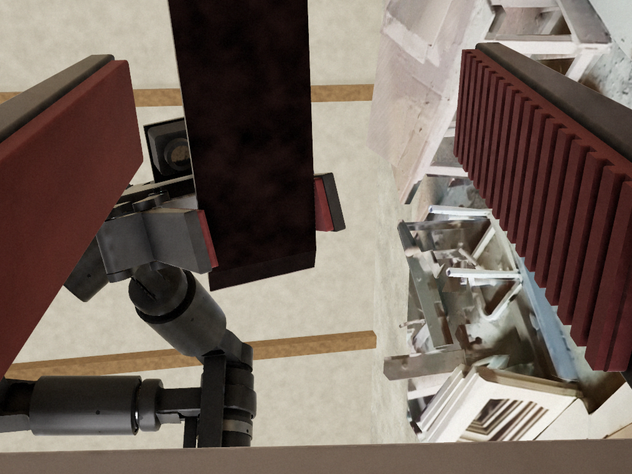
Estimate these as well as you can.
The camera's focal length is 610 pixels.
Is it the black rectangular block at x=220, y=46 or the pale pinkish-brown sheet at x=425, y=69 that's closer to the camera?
The black rectangular block
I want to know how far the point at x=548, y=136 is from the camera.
76 mm
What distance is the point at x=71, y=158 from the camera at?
87 mm
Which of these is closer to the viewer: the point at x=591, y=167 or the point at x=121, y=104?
The point at x=591, y=167
